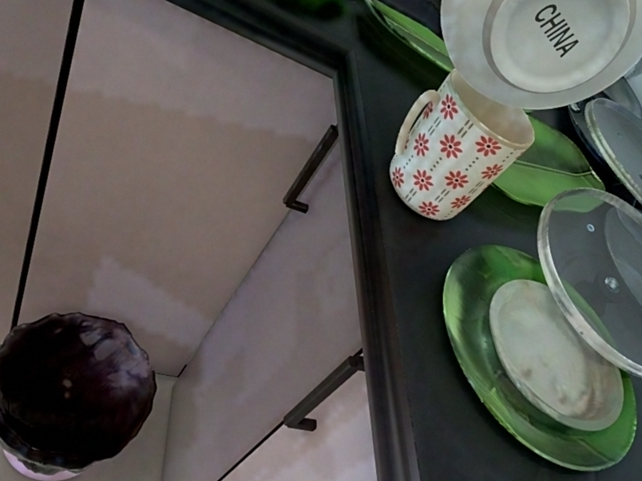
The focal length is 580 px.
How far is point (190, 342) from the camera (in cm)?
104.0
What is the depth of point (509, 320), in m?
0.449
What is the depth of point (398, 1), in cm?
25.1
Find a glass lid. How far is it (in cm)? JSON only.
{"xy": [629, 293], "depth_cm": 52.8}
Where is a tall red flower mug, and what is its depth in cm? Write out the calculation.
Position in the image: (455, 120)
Edges: (414, 104), (490, 184)
Size in the image = sqrt((490 - 414)^2 + (184 - 104)^2) = 110 px
Physical size ≈ 8.5 cm
Depth = focal length * physical size / size in the image = 580 * 8.5 / 110 = 44.8 cm
